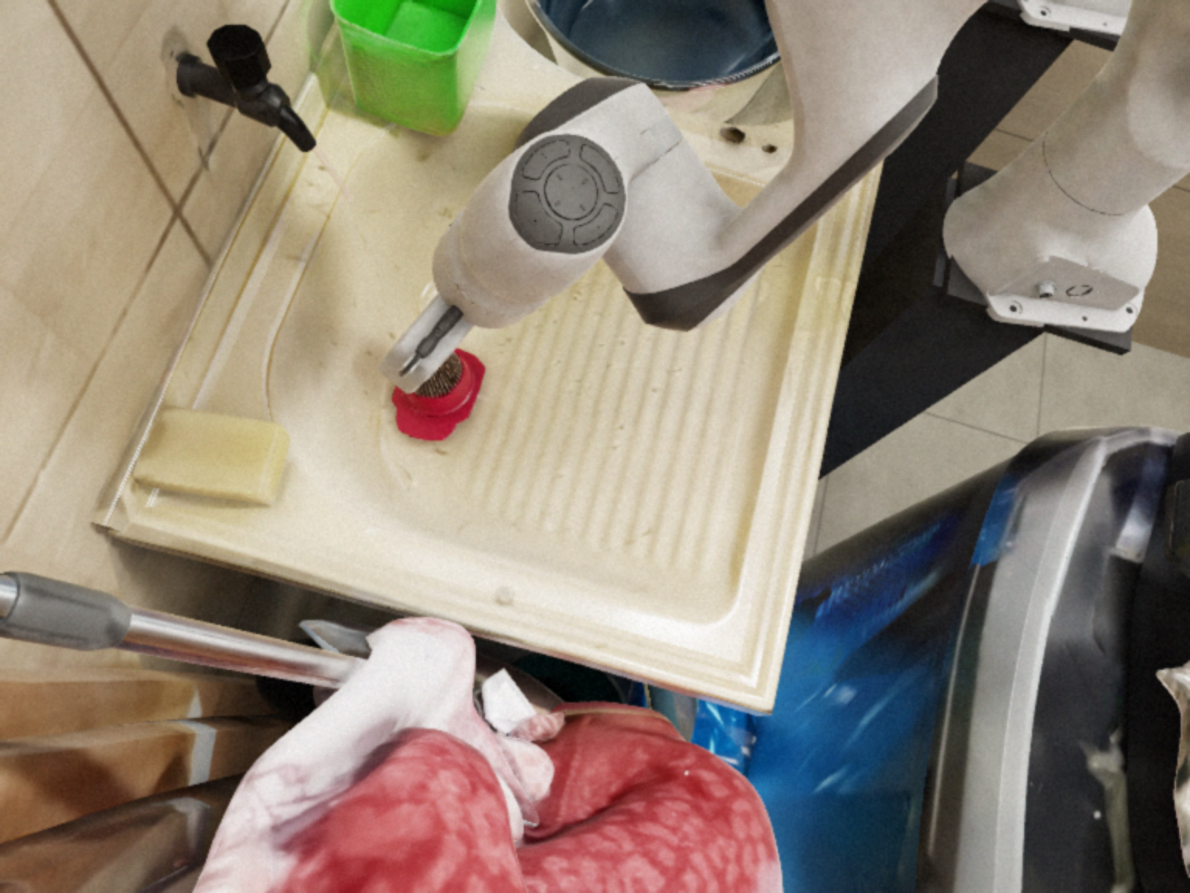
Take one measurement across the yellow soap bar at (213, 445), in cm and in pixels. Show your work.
Actual span ~ 6.6 cm
Edges: (205, 495), (219, 414)
Span in the image = sqrt((219 - 205)**2 + (495 - 414)**2) = 82 px
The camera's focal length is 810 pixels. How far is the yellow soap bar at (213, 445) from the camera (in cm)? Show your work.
Depth = focal length * actual span / span in the image = 810 * 6.6 / 82 = 65.2 cm
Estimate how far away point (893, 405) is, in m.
1.119
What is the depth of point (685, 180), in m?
0.535
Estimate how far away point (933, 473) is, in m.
1.723
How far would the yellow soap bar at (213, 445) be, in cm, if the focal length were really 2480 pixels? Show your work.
Depth = focal length * actual span / span in the image = 2480 * 6.6 / 82 = 199.6 cm
